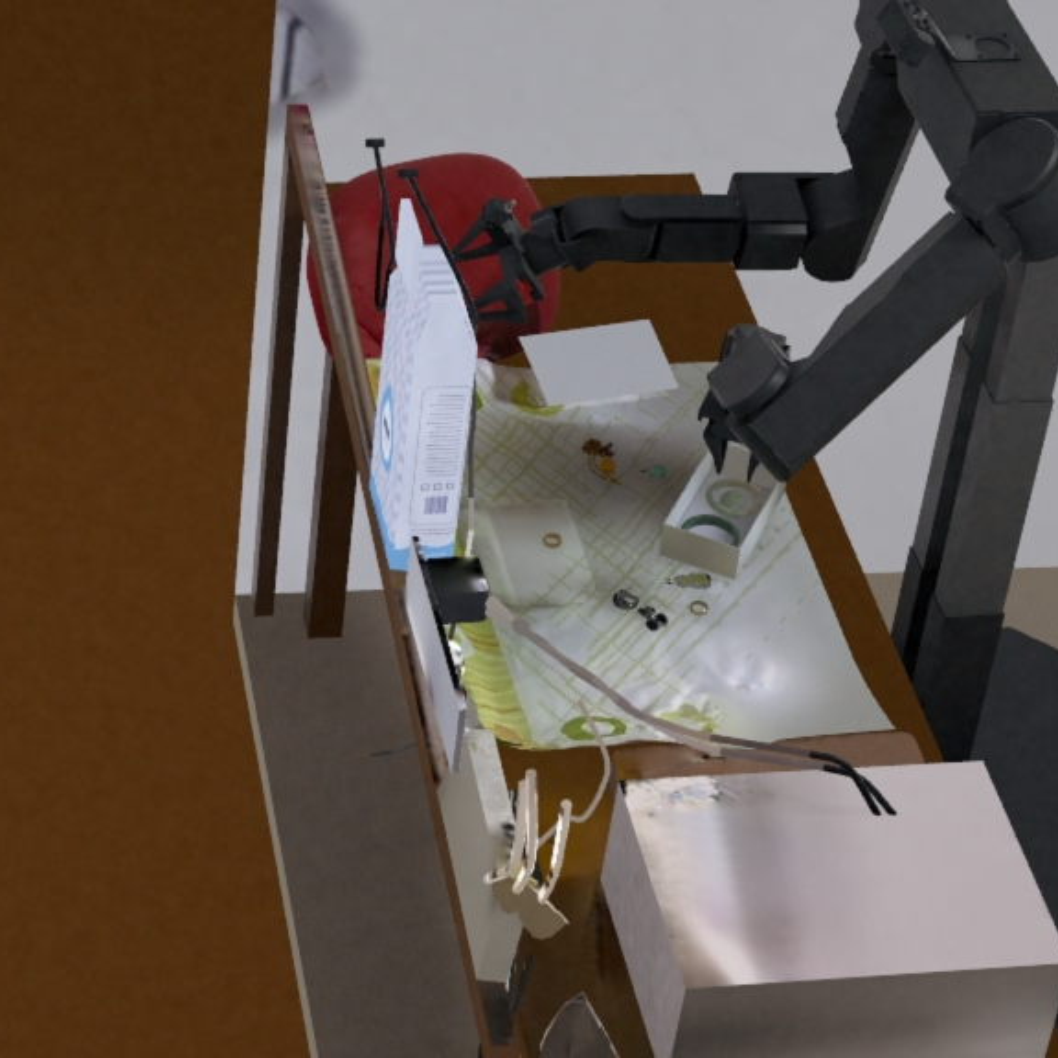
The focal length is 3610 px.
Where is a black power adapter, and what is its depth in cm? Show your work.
Pixel: (469, 583)
Edges: (452, 556), (469, 622)
Span in the image = sqrt((469 - 452)**2 + (622 - 556)**2) = 68 px
Actual span ~ 7.2 cm
Depth = focal length * actual span / span in the image = 3610 * 7.2 / 68 = 382.2 cm
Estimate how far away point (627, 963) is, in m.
3.750
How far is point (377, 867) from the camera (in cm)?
489.8
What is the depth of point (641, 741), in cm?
395.7
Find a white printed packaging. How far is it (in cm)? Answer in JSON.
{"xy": [421, 285], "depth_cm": 387.1}
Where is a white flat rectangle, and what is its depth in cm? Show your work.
Pixel: (559, 370)
Edges: (534, 371), (664, 353)
Span in the image = sqrt((664 - 534)**2 + (371 - 353)**2) = 131 px
Actual span ~ 17.1 cm
Depth = focal length * actual span / span in the image = 3610 * 17.1 / 131 = 471.2 cm
